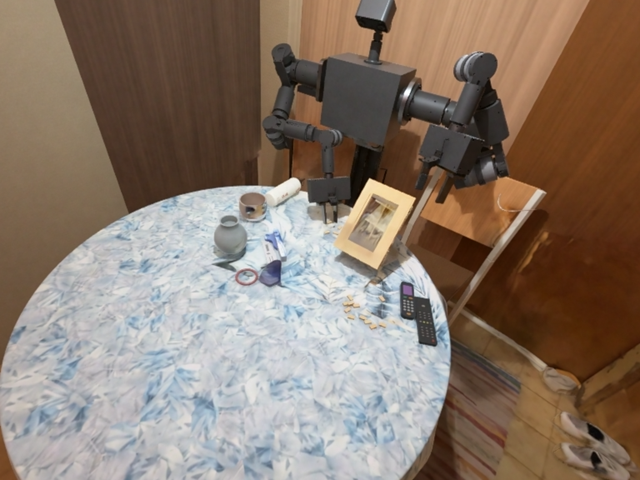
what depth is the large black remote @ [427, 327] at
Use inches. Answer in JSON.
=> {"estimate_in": 34.4}
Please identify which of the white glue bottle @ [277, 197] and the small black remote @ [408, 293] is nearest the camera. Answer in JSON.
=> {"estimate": "small black remote"}
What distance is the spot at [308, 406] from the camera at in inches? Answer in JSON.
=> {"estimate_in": 27.1}
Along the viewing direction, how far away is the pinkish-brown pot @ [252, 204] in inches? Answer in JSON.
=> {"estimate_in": 47.6}
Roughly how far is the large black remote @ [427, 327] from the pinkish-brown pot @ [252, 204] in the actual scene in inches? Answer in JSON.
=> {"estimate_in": 30.0}
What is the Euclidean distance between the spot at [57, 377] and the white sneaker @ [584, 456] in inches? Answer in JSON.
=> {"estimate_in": 76.0}
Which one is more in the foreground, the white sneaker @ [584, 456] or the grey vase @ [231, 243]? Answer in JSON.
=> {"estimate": "grey vase"}
